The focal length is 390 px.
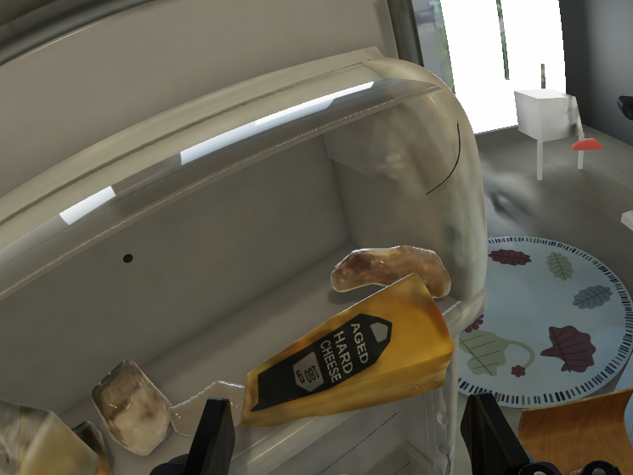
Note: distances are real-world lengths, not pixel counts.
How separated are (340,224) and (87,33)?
238mm

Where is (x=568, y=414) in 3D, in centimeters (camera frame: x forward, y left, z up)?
(82.6, -69.5, -49.0)

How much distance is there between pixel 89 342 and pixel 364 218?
8.75 inches

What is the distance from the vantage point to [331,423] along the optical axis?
0.195 meters

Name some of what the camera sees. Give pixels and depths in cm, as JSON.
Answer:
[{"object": "pale pack", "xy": [25, 443], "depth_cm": 12.9}]

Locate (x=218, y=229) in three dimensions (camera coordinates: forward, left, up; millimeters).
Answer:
(261, 68, 5)

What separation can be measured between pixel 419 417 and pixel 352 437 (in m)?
0.092

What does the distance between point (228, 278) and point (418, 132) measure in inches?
6.57

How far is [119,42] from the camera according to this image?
144 millimetres

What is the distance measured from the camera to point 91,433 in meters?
0.186

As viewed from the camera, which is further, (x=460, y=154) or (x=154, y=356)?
(x=154, y=356)

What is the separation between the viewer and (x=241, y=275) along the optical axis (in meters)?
0.283

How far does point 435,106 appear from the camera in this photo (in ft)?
0.611

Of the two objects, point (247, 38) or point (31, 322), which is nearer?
point (247, 38)

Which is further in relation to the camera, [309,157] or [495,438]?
[309,157]

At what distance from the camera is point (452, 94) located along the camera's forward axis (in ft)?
0.630

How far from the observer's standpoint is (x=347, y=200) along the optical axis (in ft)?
0.994

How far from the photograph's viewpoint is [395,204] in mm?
252
